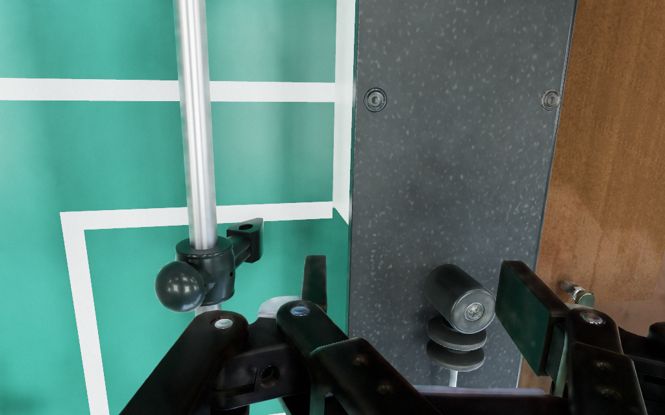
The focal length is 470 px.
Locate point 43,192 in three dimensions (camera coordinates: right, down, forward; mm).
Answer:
(-196, -10, 316)

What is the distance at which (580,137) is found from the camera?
124.5 centimetres

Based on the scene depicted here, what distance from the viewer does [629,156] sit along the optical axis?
1296 mm

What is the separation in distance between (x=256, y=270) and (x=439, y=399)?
0.28 m

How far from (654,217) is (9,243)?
157.6 cm

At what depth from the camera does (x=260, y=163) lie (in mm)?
342

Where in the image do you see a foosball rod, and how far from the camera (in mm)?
(205, 256), 258 mm

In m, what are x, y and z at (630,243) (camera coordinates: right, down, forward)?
(0.883, 0.107, 1.386)

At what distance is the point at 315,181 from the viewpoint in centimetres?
35.5

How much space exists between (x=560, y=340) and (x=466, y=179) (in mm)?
136

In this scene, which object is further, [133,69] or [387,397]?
[133,69]

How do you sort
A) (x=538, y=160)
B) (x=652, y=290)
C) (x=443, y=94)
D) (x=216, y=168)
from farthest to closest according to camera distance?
(x=652, y=290)
(x=216, y=168)
(x=538, y=160)
(x=443, y=94)

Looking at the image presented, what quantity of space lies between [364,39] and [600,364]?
0.17 meters

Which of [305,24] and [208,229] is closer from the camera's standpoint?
[208,229]

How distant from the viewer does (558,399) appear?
0.309 feet

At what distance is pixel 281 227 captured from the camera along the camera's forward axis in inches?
14.15

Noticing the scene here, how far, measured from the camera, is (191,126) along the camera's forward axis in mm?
245

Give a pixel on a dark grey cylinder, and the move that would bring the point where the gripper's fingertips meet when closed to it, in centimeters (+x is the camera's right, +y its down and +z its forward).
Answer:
(470, 317), offset (4.2, 3.1, 6.6)

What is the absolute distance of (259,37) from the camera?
318mm
